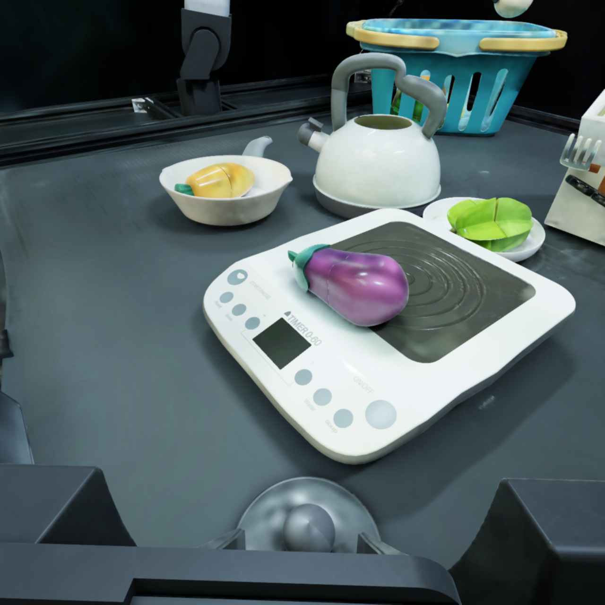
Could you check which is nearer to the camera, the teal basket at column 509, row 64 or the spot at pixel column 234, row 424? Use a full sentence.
Between the teal basket at column 509, row 64 and the spot at pixel column 234, row 424, the one closer to the camera is the spot at pixel column 234, row 424.

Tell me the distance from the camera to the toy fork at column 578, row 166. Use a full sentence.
Relative to the camera, the toy fork at column 578, row 166 sits at a depth of 31 cm.

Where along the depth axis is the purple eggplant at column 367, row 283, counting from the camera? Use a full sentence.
Relative to the camera, the purple eggplant at column 367, row 283 sits at a depth of 19 cm.

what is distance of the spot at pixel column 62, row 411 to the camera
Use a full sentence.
The spot at pixel column 62, row 411 is at a depth of 21 cm.

